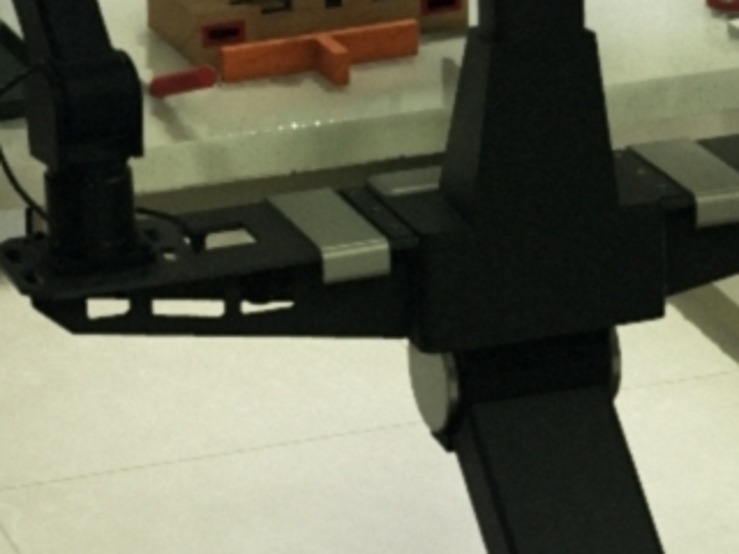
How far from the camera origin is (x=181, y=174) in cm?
344.1

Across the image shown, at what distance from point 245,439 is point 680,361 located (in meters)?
0.57

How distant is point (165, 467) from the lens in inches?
190.96

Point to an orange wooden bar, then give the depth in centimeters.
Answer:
[379, 42], 360.2 centimeters

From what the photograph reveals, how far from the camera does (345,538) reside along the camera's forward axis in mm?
4672

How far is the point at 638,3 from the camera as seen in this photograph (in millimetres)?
3745

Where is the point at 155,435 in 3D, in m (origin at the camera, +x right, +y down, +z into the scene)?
(-0.251, 0.186, 4.934)

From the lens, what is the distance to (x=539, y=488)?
318.2 centimetres

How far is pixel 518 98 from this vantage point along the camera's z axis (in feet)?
10.19

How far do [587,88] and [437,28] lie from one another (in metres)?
0.56

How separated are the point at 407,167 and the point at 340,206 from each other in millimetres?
2425

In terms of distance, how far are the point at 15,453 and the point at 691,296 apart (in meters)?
0.94

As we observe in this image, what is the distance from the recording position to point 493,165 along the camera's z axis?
3118 mm

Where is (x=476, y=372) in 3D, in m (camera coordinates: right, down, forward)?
(0.082, 0.073, 3.199)

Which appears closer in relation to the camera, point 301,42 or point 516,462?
point 516,462

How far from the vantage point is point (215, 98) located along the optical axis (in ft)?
11.57

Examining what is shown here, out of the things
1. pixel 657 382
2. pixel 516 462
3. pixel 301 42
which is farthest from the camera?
pixel 657 382
